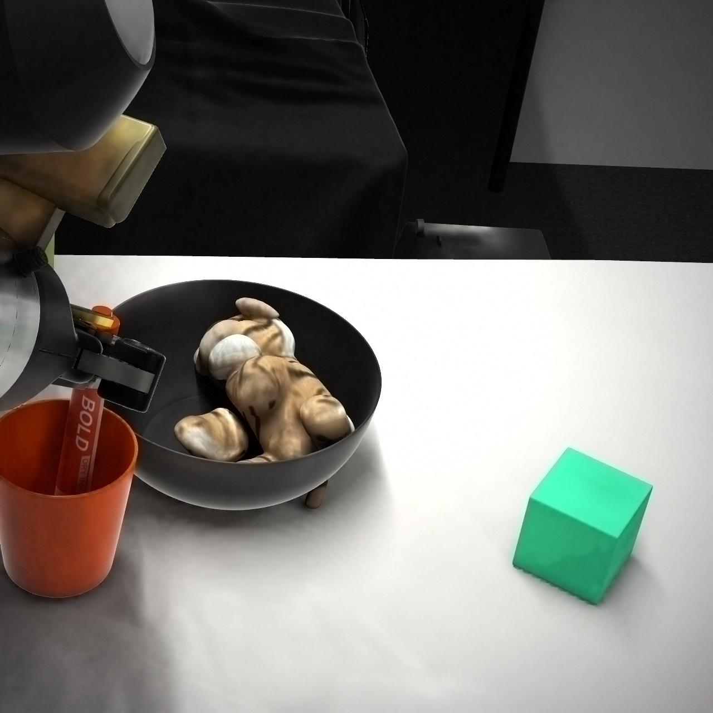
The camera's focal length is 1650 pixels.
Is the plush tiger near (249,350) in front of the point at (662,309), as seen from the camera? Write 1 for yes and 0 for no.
1
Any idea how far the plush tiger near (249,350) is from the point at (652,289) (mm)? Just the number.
358
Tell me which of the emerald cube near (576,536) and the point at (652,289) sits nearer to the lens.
emerald cube near (576,536)
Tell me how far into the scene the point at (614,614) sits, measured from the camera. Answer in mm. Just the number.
918
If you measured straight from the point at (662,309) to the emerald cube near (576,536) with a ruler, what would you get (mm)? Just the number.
307
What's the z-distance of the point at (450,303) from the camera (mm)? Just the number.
1135
